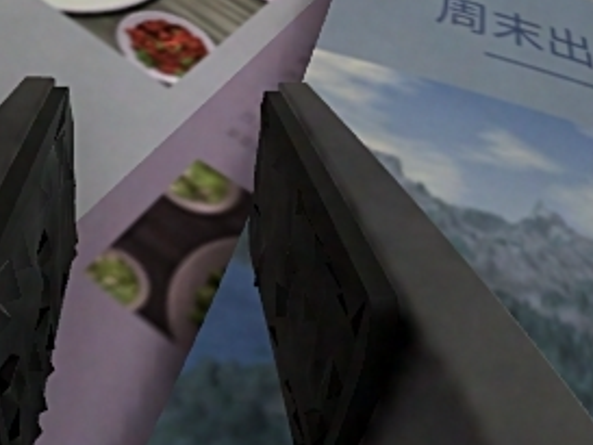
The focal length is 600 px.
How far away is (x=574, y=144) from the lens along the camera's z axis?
13.5cm

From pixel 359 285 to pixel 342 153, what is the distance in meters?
0.019

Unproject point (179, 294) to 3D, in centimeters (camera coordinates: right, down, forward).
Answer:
(-2.1, 1.3, 10.7)

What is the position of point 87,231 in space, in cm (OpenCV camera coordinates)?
(-4.0, 0.2, 11.0)

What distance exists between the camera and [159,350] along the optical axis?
10.1 centimetres

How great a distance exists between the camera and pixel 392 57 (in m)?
0.144

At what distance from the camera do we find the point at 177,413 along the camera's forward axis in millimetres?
93

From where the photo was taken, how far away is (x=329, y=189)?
0.169ft

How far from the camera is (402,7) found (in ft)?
0.513

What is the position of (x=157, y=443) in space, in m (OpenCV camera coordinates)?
(-0.020, 0.036, 0.090)

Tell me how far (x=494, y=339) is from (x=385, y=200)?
17mm

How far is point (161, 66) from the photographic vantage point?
13.4 cm

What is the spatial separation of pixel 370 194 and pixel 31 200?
1.12 inches

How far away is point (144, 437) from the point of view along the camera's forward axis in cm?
9.2

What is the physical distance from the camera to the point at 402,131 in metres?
0.131
